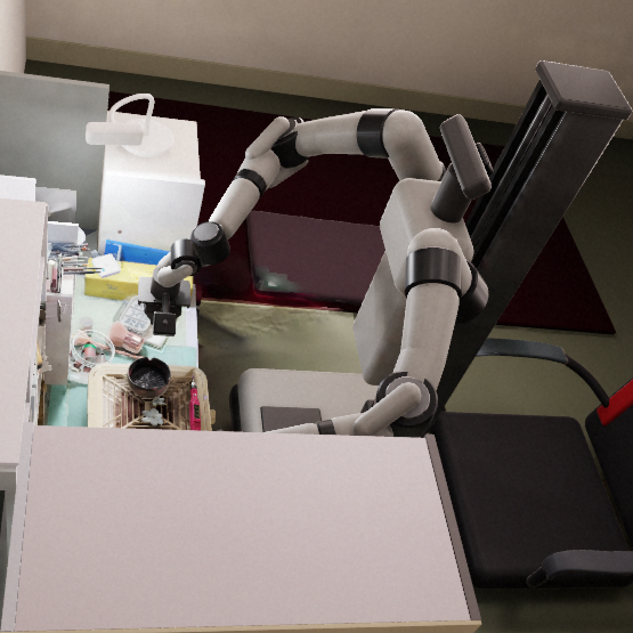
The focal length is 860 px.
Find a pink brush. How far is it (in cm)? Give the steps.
Location: (132, 345)
Opposite edges: (109, 328), (140, 350)
Size in pixels = √((140 − 109)² + (350 − 328)²) = 38 px
Actual size ≈ 7.9 cm
Depth = focal length × actual size ÷ size in pixels = 860 × 7.9 ÷ 38 = 178.8 cm
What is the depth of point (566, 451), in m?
2.316
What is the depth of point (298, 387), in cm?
213.3
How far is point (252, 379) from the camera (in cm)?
211.9
